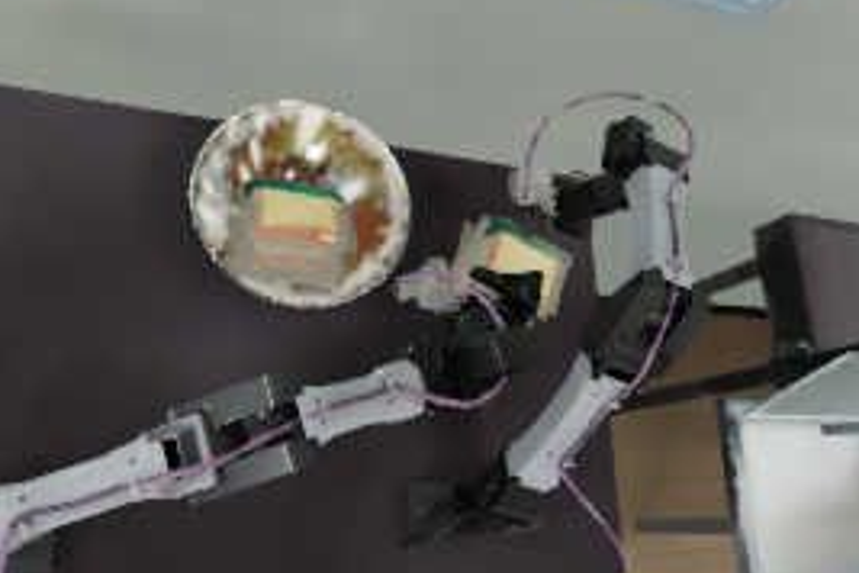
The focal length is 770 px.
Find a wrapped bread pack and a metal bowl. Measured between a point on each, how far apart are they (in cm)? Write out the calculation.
Wrapped bread pack: pixel (329, 217), depth ≈ 105.5 cm
Metal bowl: pixel (313, 146), depth ≈ 109.6 cm
Difference in the image plane ≈ 10.7 cm
Depth difference = 109.6 - 105.5 = 4.1 cm
Straight-line distance = sqrt(difference in the image plane^2 + depth difference^2) = sqrt(10.7^2 + 4.1^2) = 11.5 cm
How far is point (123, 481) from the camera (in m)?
0.703
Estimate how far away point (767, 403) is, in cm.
114.7
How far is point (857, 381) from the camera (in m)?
1.110
